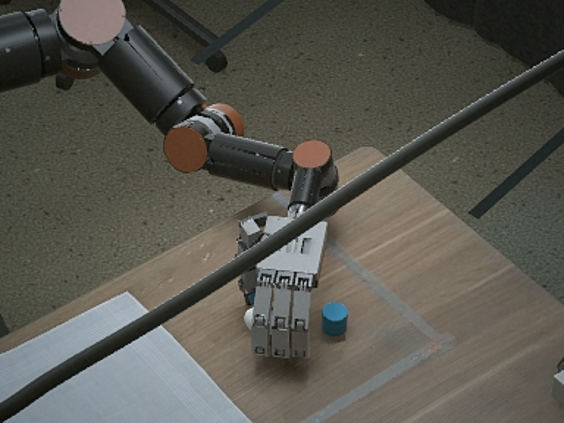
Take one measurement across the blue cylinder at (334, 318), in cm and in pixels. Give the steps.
Real size ≈ 5.6 cm
Opposite edges: (334, 302), (334, 336)
Size in the image = 336 − 302 = 34 px
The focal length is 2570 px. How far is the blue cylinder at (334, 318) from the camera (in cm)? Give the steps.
Depth = focal length × real size ÷ size in the image = 2570 × 5.6 ÷ 34 = 423.3 cm
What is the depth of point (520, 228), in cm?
581.7
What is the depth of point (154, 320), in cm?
316.3
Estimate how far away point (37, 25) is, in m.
4.569
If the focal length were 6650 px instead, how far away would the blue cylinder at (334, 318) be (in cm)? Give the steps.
Depth = focal length × real size ÷ size in the image = 6650 × 5.6 ÷ 34 = 1095.3 cm
